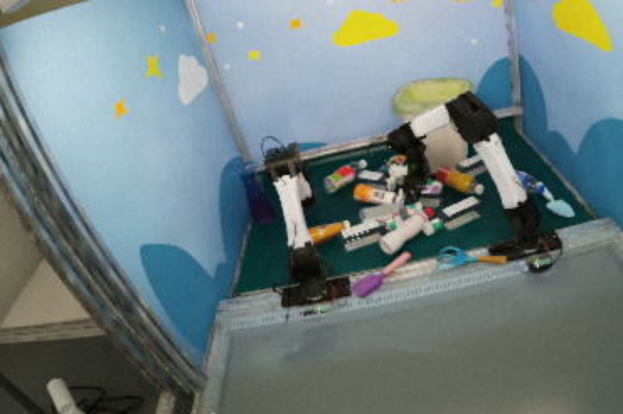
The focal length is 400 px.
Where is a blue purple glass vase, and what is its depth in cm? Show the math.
Position in the image: (260, 212)
Edge pixels: (242, 163), (269, 222)
Span in the image = sqrt((269 - 242)**2 + (222 - 163)**2) = 65 px
Real span ~ 23.4 cm
Depth = focal length * real span / span in the image = 400 * 23.4 / 65 = 144.0 cm
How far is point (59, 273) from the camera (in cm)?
67.8
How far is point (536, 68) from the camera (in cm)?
136.7
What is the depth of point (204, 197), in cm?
125.5
